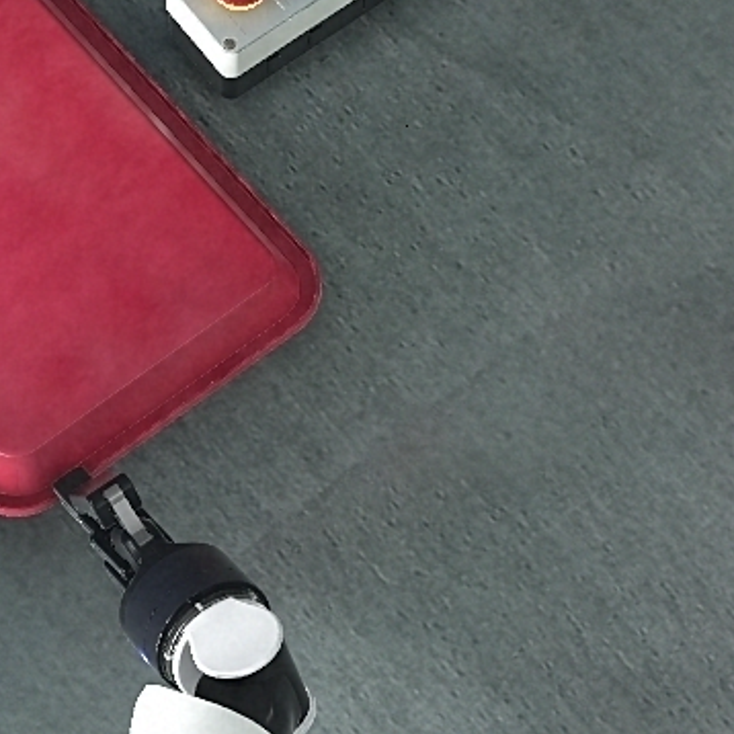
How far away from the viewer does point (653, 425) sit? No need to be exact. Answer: I'd estimate 11 ft.
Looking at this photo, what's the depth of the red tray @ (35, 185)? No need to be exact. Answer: It's about 11 ft away.
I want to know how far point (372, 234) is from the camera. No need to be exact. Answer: 11 ft.
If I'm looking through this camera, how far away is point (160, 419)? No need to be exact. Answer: Roughly 11 ft from the viewpoint.
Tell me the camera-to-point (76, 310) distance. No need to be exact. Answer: Depth: 11 ft.
